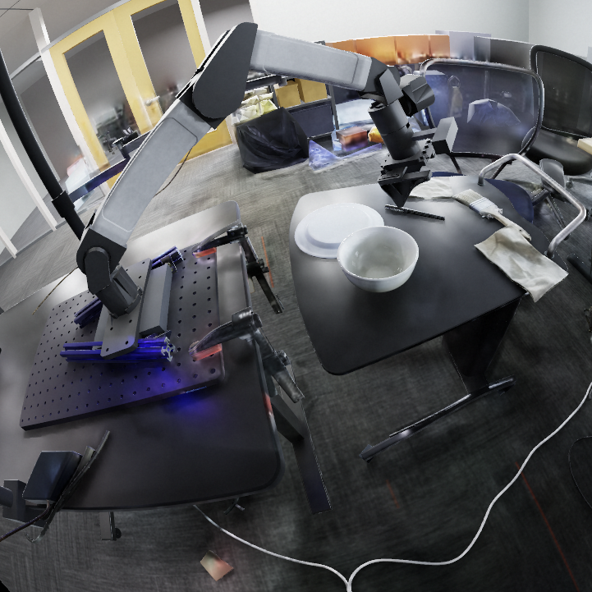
### distance camera the paint brush at <479, 208>
a) 4.982 meters
b) 0.566 meters
c) 1.169 meters
d) 2.413 meters
b

### distance camera the white bowl at <365, 260>
a) 0.060 meters
b) 0.541 meters
c) 0.125 meters
d) 0.260 meters
b

### distance camera point <425, 353>
a) 2.399 meters
b) 1.133 meters
c) 5.083 meters
d) 0.535 meters
b

### distance camera the wrinkled paper at <543, 278>
a) 0.399 meters
b) 0.234 meters
c) 0.137 meters
d) 0.680 meters
a

### distance camera point <190, 231>
a) 0.635 meters
b) 2.099 meters
c) 1.155 meters
a

### distance camera point <229, 376>
a) 0.375 meters
b) 0.665 meters
a

### What is the depth value of point <301, 217>?
a) 1.461 meters
b) 0.706 meters
b

